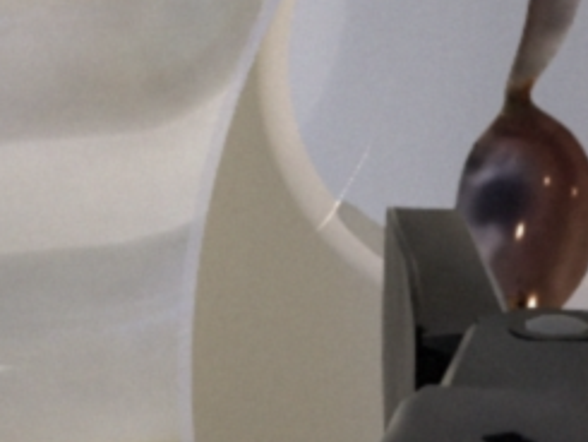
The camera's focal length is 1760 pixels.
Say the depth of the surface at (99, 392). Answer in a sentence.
The camera is 370 mm from the surface at (99, 392).
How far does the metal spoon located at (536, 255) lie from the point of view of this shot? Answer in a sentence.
I'd say 360 mm.
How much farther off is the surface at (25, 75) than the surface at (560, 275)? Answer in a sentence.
It's 179 mm deeper.
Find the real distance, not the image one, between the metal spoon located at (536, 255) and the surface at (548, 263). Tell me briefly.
About 3 mm, straight-line.
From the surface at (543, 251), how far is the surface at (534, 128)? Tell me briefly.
About 29 mm apart.
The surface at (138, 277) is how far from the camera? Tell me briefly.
373 mm.
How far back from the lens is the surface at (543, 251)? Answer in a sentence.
I'd say 360 mm.
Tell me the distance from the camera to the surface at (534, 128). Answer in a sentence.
The depth is 344 mm.
